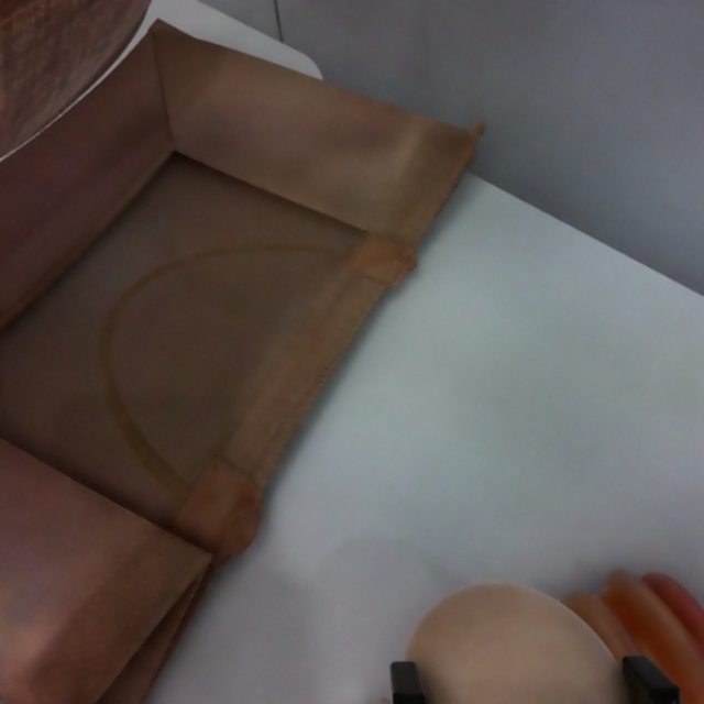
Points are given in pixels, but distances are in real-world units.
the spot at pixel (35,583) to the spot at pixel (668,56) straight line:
352 millimeters
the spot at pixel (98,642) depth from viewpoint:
245 millimeters
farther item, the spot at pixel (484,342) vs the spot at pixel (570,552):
The spot at pixel (484,342)
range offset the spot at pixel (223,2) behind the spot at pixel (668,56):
202 millimeters
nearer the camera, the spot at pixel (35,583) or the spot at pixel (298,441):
The spot at pixel (35,583)
